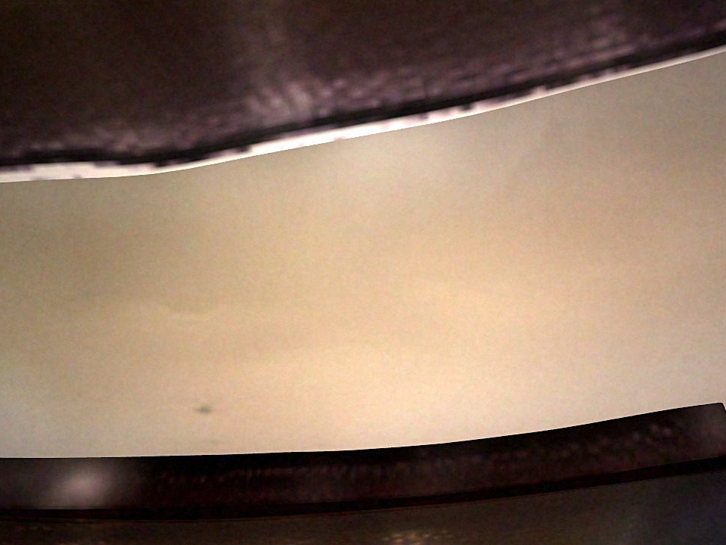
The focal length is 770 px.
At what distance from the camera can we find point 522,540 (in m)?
0.241

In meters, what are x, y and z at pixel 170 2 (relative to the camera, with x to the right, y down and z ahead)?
(-0.037, -0.051, 0.146)

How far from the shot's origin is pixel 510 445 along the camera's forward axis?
24.1 centimetres

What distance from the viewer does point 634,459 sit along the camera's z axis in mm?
227

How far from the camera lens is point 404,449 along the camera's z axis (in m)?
0.246

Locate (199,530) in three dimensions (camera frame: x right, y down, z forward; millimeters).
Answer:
(-50, 79, 236)

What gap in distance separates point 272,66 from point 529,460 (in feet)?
0.478

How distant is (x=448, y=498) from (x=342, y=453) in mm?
37

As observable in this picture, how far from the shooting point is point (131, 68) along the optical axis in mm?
155

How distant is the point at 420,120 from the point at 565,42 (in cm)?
3.3

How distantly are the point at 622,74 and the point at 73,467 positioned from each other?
7.88 inches

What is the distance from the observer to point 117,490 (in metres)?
0.240

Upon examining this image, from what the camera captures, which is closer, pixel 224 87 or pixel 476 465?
pixel 224 87

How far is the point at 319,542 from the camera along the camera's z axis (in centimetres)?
24.0

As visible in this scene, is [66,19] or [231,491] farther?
[231,491]

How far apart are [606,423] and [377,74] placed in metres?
0.140

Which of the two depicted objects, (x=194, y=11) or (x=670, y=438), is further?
(x=670, y=438)

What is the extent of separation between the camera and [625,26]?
15.0 centimetres

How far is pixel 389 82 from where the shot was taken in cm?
15.7

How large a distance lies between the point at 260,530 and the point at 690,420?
0.136m

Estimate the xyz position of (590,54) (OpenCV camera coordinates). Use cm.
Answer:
(4.6, -4.4, 15.4)
